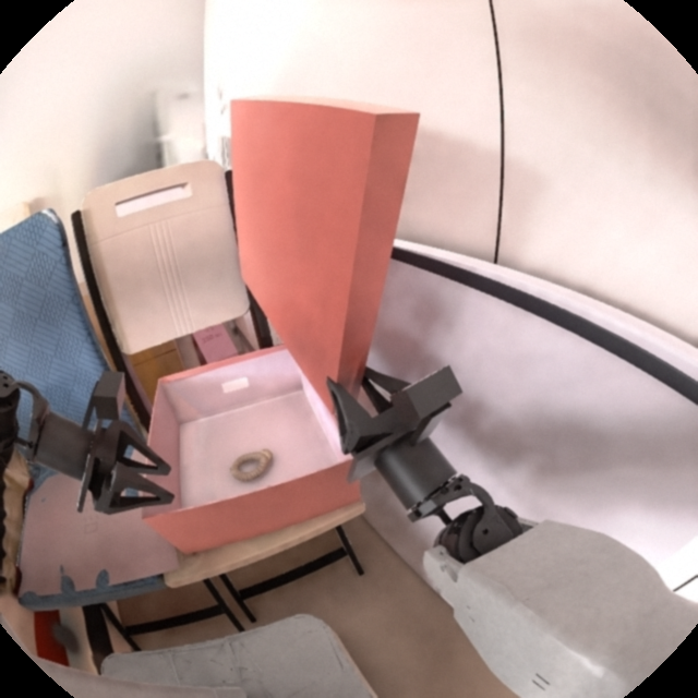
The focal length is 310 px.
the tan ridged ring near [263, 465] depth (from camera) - 19 inches
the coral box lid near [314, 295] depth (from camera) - 11 inches
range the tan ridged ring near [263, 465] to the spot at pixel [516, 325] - 17 inches
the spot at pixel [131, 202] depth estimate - 16 inches
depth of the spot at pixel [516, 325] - 10 inches
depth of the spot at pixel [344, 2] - 10 inches
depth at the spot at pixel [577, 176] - 7 inches
